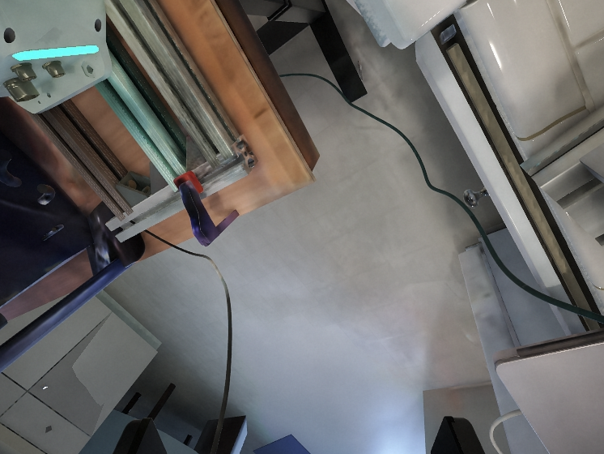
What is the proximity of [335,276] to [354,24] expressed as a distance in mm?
1078

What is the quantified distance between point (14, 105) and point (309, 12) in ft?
2.075

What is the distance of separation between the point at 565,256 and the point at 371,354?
1.620 m

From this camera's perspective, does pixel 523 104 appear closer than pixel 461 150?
Yes

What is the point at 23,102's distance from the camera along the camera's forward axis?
37.5 cm

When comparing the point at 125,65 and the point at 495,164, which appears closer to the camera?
the point at 495,164

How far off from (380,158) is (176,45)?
966 millimetres

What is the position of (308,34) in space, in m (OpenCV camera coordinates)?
(0.023, -0.655, 1.028)

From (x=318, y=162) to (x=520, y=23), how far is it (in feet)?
3.547

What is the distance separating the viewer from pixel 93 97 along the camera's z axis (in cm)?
39.9

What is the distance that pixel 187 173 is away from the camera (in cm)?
35.7

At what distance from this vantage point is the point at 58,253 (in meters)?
0.478

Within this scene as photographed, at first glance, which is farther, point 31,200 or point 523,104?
point 31,200

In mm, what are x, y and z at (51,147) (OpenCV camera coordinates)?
(-386, -123, 467)

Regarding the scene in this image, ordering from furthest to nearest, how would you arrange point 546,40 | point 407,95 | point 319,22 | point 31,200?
point 407,95 > point 319,22 > point 31,200 > point 546,40

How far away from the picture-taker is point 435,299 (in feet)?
4.756

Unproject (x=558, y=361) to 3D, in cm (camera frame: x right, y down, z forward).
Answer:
(24.6, 12.8, 29.0)

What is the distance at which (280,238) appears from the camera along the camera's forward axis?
60.16 inches

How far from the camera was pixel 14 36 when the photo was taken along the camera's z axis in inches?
9.71

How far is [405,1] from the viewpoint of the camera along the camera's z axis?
0.653ft

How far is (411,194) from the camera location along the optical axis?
121.5 cm

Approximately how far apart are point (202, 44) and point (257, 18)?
0.893 metres

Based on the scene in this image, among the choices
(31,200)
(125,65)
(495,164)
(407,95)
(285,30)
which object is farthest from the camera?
(407,95)
